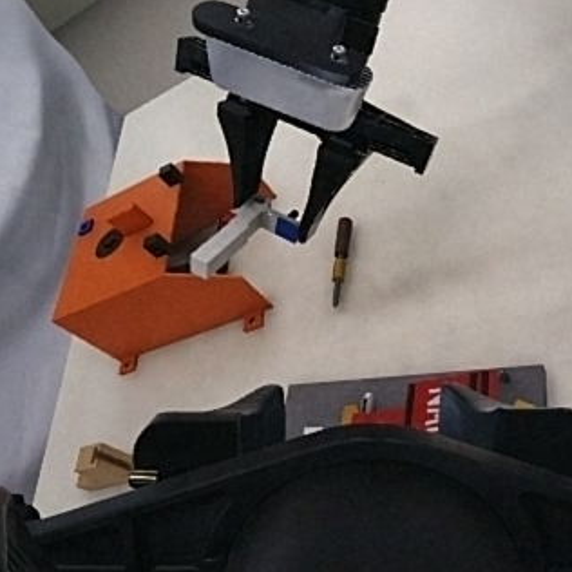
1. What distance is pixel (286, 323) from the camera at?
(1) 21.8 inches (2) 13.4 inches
1
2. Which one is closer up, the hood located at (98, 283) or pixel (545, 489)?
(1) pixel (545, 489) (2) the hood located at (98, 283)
1
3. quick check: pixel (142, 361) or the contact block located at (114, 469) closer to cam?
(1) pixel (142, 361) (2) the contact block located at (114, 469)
2
